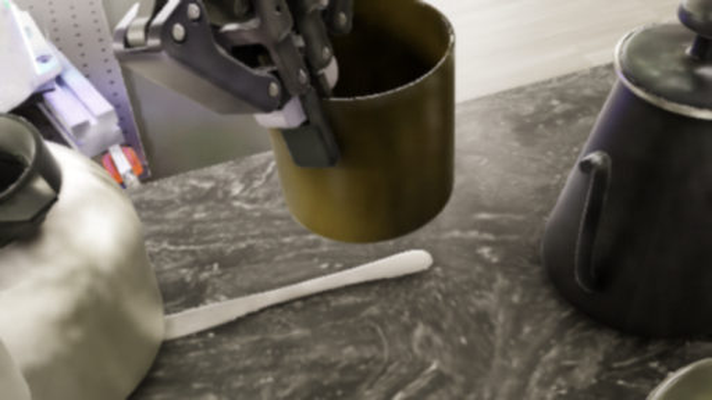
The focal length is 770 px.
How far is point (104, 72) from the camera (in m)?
0.909
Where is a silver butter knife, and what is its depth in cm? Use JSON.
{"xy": [214, 313], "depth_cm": 50.8}
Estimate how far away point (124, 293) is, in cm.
42.7
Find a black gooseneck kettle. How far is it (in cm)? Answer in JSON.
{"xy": [643, 240], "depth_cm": 44.6}
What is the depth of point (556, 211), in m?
0.512
